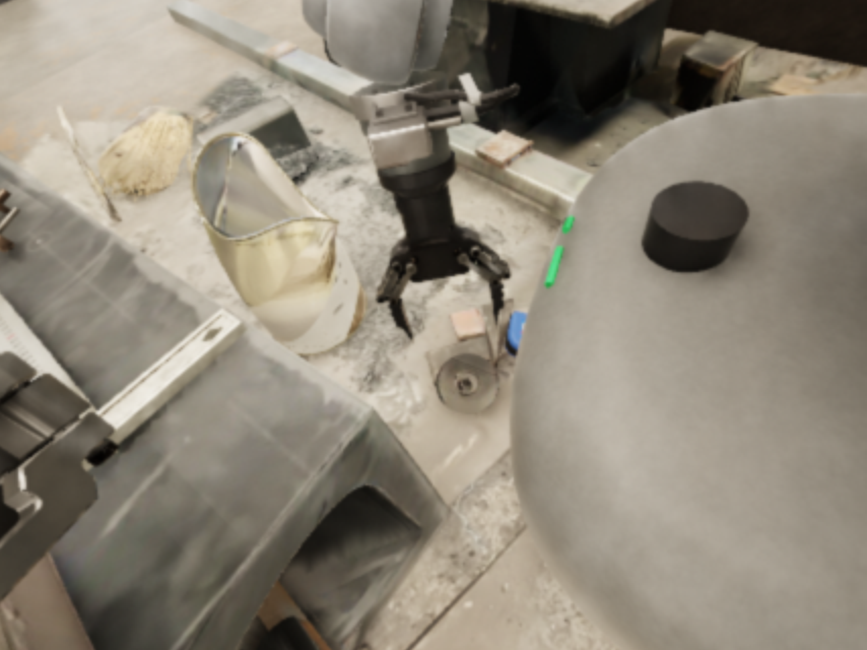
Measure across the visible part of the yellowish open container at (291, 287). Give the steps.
Real size: about 14.2 cm
Endpoints: (227, 274), (321, 211)
Size in pixels = sqrt((321 - 227)^2 + (274 - 211)^2) = 113 px
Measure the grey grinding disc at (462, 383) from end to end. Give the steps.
Real size: about 8.1 cm
Endpoints: (437, 383), (498, 383)
Size in pixels = 498 - 437 = 61 px
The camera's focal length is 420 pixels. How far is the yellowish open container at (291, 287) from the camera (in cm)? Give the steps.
Distance from the camera = focal length * real size / size in pixels = 420 * 14.2 / 113 = 52.8 cm
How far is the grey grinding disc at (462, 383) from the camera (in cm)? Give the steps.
Distance from the camera = focal length * real size / size in pixels = 420 * 8.1 / 61 = 55.8 cm
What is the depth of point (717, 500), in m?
0.219
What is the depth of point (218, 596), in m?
0.214
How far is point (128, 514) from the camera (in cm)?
24.8
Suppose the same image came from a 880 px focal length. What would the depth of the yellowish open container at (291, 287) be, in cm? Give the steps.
Distance from the camera = focal length * real size / size in pixels = 880 * 14.2 / 113 = 110.6 cm
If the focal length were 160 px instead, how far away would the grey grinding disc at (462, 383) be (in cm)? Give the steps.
Distance from the camera = focal length * real size / size in pixels = 160 * 8.1 / 61 = 21.2 cm
